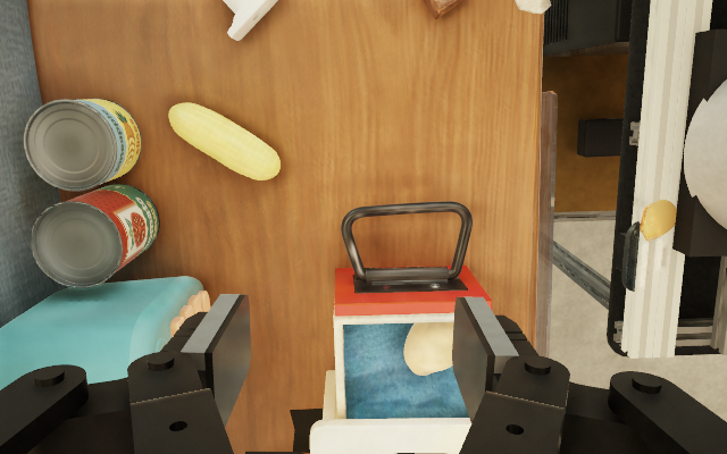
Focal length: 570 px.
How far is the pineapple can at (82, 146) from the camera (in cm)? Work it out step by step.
Physical size ≈ 6.4 cm
Edges: (82, 99), (82, 190)
Size in the image = 190 − 99 = 91 px
Depth = focal length × physical size / size in the image = 570 × 6.4 / 91 = 40.1 cm
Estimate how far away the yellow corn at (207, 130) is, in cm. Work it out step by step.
Physical size ≈ 9.2 cm
Edges: (170, 107), (277, 173)
Size in the image = √((277 − 170)² + (173 − 107)²) = 126 px
Depth = focal length × physical size / size in the image = 570 × 9.2 / 126 = 41.6 cm
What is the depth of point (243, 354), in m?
0.148
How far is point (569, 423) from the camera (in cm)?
10.5
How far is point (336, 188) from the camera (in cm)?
46.8
